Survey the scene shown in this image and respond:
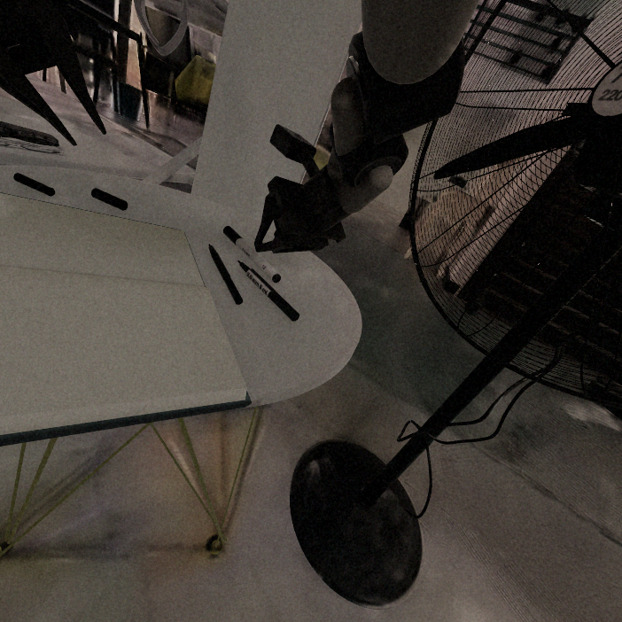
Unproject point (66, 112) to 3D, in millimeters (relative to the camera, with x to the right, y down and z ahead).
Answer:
(-769, -624, 910)

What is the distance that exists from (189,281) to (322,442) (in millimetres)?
894

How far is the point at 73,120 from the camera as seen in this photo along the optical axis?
85.4 cm

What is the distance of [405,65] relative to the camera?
0.492ft

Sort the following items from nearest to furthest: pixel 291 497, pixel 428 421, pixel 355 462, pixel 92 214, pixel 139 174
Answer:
pixel 92 214
pixel 428 421
pixel 139 174
pixel 291 497
pixel 355 462

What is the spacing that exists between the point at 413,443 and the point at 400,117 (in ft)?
2.349

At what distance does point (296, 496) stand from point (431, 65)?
3.135 ft

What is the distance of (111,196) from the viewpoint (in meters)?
0.383

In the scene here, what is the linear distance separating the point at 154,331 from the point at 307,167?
0.243 meters

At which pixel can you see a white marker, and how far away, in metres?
(270, 270), 0.391 metres

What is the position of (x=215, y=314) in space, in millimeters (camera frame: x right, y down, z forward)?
(-88, 4, 264)

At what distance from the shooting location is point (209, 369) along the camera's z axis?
20.9 cm

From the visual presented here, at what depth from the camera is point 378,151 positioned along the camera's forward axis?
0.228 meters

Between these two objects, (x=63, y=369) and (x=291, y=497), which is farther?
(x=291, y=497)

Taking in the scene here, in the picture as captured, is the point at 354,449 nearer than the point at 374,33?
No

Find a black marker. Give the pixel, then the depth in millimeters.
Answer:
[221, 268], 349 millimeters

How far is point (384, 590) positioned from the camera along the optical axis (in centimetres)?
71.1

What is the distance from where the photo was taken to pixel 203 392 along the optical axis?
19.0 cm

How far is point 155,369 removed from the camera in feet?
0.622
